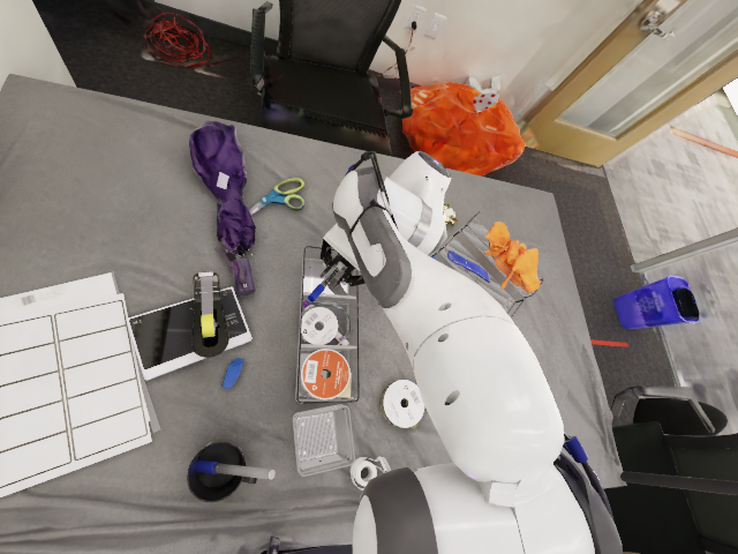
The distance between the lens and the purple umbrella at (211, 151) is 73.4 cm.
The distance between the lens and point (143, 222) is 71.0 cm.
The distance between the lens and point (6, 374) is 55.5 cm.
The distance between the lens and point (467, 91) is 192.3 cm.
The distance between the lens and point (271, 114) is 123.9 cm.
